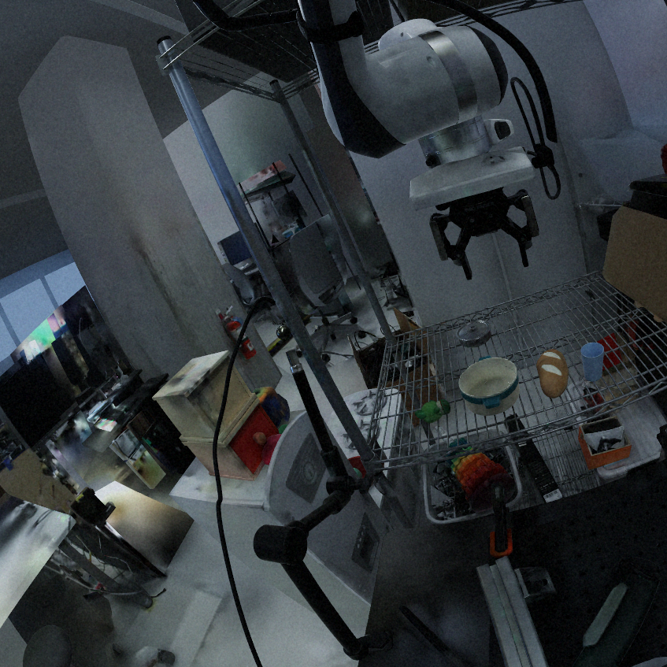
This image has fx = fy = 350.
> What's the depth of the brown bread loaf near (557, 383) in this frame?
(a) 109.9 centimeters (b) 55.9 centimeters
b
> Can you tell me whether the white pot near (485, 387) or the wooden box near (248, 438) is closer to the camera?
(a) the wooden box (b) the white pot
a
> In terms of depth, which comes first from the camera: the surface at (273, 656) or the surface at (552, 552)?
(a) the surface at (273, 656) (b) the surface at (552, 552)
b
